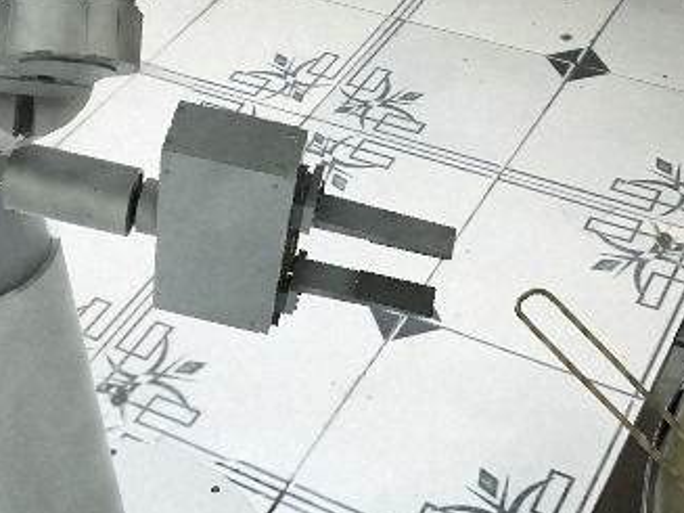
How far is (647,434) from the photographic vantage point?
3.707 feet

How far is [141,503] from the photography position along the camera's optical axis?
5.650 feet

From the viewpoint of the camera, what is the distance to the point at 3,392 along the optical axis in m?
1.228

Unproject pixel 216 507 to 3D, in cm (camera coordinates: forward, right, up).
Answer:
(171.5, -16.6, -33.1)

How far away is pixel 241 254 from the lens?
0.830 meters

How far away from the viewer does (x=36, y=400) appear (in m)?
1.252

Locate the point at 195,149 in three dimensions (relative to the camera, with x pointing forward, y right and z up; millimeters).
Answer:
(770, -87, 64)

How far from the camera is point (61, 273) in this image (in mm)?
1216

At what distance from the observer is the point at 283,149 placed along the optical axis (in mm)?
780

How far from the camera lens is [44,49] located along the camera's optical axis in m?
0.534

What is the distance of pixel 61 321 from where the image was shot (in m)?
1.232

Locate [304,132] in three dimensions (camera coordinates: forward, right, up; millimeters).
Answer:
(791, -23, 75)
